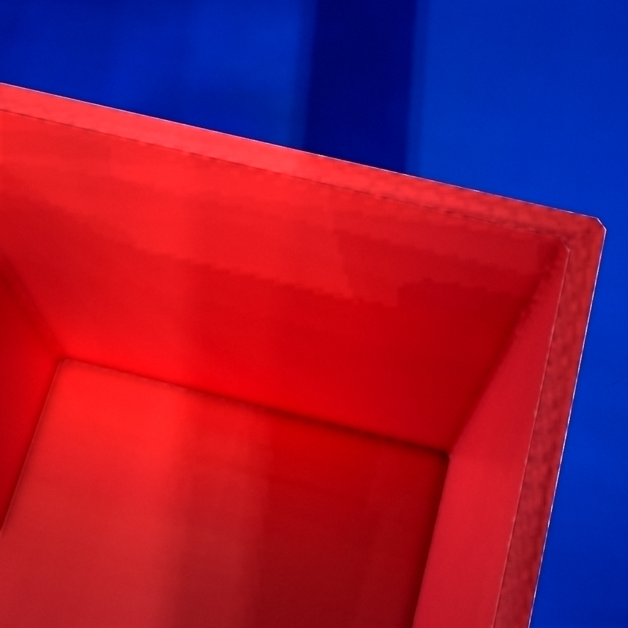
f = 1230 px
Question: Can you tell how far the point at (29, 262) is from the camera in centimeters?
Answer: About 62.7 centimetres

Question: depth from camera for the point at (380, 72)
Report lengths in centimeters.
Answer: About 83.5 centimetres

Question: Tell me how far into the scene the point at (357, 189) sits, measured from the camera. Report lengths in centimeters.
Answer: About 47.4 centimetres

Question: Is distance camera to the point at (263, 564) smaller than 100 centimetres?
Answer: Yep

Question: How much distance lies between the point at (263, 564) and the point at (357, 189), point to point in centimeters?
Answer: About 30.9 centimetres

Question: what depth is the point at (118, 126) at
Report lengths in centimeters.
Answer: About 48.4 centimetres

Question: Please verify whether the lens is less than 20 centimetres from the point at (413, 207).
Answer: Nope

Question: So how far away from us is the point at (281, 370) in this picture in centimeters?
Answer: About 67.7 centimetres

